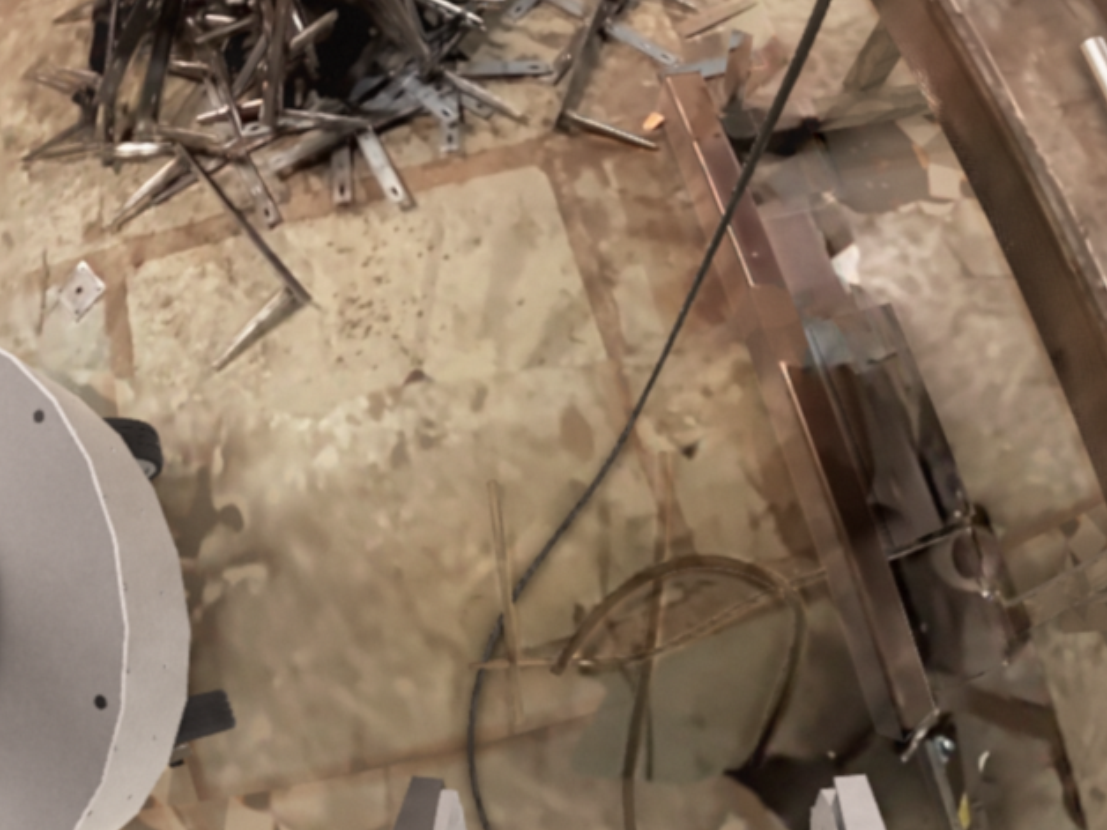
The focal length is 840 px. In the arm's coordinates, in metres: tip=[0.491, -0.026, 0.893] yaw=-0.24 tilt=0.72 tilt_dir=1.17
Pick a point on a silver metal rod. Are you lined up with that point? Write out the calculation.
Silver metal rod: pixel (1102, 57)
Where the gripper would land, going straight down: (526, 646)
Error right in the image ≈ 0.249 m
Error up in the image ≈ 0.276 m
Image right, in the arm's axes = (cos(yaw), sin(yaw)) = (cos(-0.24), sin(-0.24)) = (0.971, -0.238)
Image up, in the arm's axes = (-sin(yaw), cos(yaw)) = (0.238, 0.971)
Move = error right · image right + error up · image up = 0.249 · (0.971, -0.238) + 0.276 · (0.238, 0.971) = (0.307, 0.209) m
Goal = tip + move = (0.491, -0.026) + (0.307, 0.209) = (0.798, 0.183) m
Distance to move = √(0.307² + 0.209²) = 0.371 m
Lined up (within 0.02 m)? 0.371 ≥ 0.02, so no
